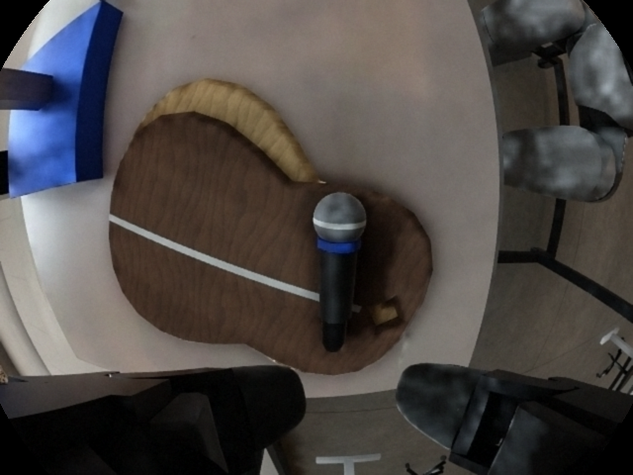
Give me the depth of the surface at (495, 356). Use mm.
The surface at (495, 356) sits about 1055 mm away.
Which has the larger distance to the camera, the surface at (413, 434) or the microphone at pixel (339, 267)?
The surface at (413, 434), it's more distant.
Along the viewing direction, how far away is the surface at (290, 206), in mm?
Around 106 mm.
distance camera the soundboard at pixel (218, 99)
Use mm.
I'd estimate 96 mm.
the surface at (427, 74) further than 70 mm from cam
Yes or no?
yes
